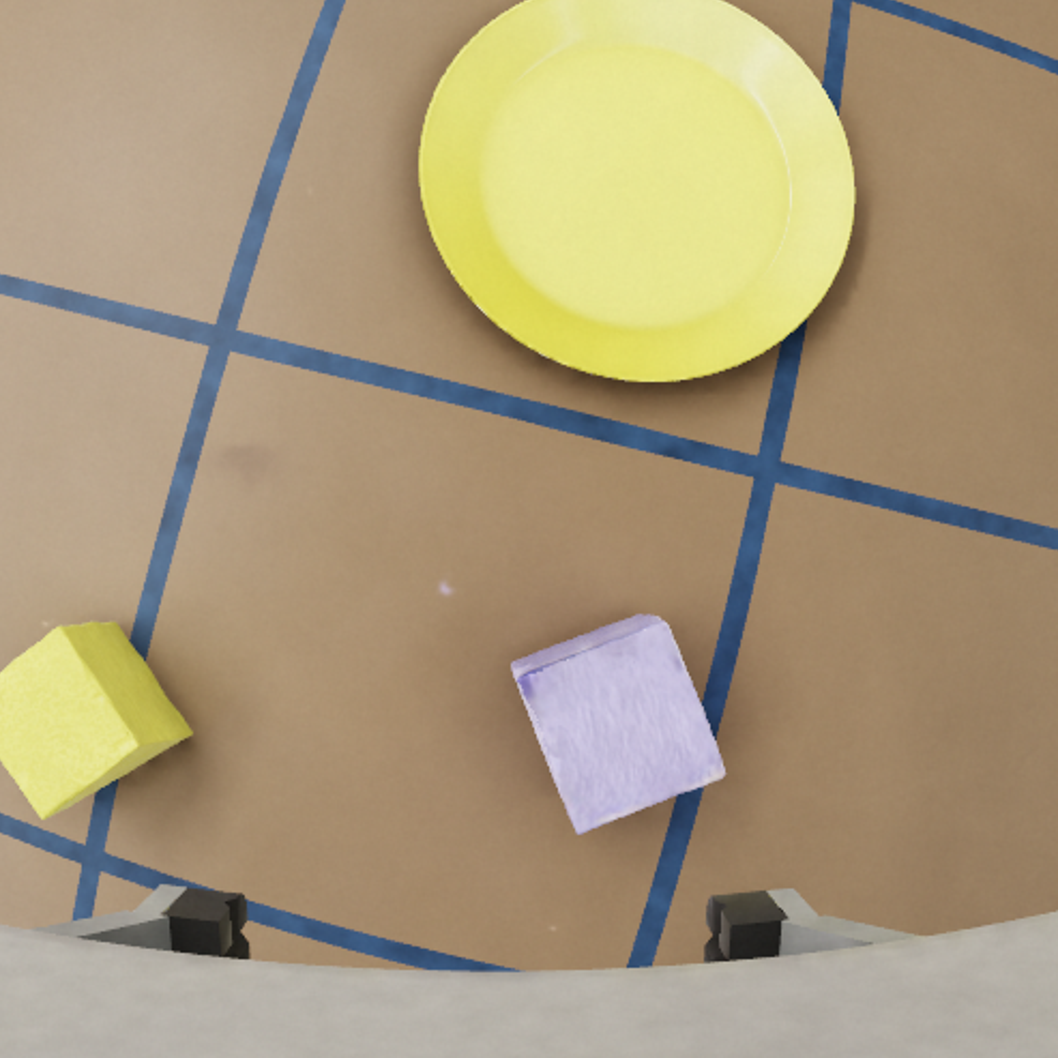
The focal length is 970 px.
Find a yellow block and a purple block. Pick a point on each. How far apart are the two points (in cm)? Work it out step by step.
Yellow block: pixel (106, 722), depth ≈ 31.8 cm
Purple block: pixel (604, 715), depth ≈ 31.9 cm
Gap in the image plane ≈ 17.7 cm
Depth gap = 31.9 − 31.8 = 0.1 cm
Total distance = √(gap in the image plane² + depth gap²) = √(17.7² + 0.1²) = 17.7 cm
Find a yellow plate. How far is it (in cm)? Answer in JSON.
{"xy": [629, 147], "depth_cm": 41.4}
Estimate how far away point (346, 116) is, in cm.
42.1
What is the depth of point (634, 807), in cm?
31.4
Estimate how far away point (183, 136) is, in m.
0.419
